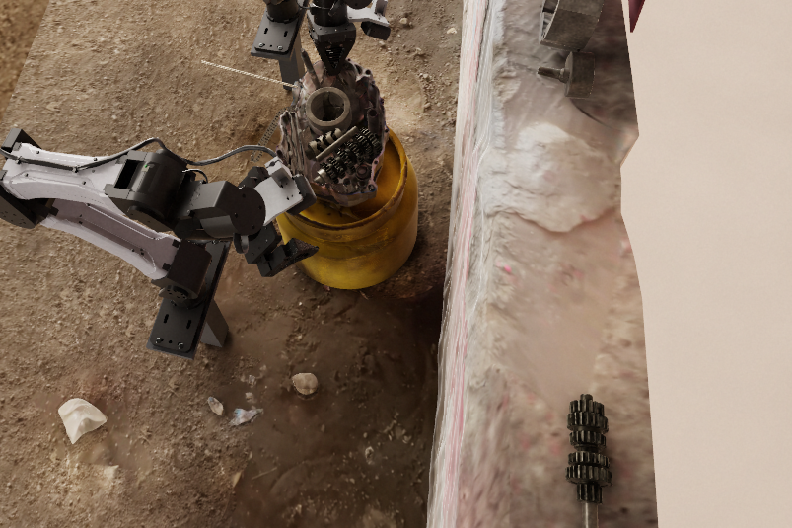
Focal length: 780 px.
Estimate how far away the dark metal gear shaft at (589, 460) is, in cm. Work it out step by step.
Physical size ≈ 3.9 cm
Endpoints: (568, 460), (609, 460)
Apparent size = 609 - 568 = 41 px
Distance from the camera = focal length · physical size / apparent size = 780 · 3.9 / 41 = 74.2 cm
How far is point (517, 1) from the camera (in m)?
1.10
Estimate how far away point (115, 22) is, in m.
1.93
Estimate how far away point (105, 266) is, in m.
1.60
